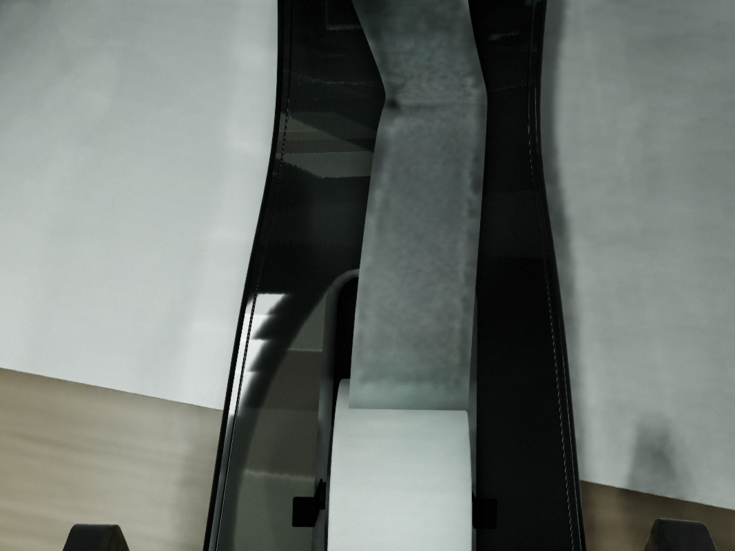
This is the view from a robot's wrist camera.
Operator: Is it the case that the point at (297,334) lies farther from the camera than the point at (720,242)? Return a boolean.
Robot: False
Operator: Going by depth from the camera, is the point at (519,257) the nearer one relative to the point at (158,544)? Return a boolean.
Robot: True
Operator: Which lies at the greater depth: the point at (9,441) or the point at (433,255)? Tell me briefly.
Robot: The point at (9,441), I'd say.
Operator: depth of the point at (275,419)
Tell me briefly.
Robot: 4.6 inches.
Operator: Could you tell me how far apart the point at (9,441) and the point at (275,419) really are? Tell me briefly.
Robot: Estimated: 4.1 inches.
Operator: How much distance lies between the point at (720,242) and the point at (297,334), point to point? Answer in a sentence.
Robot: I'd say 4.2 inches.
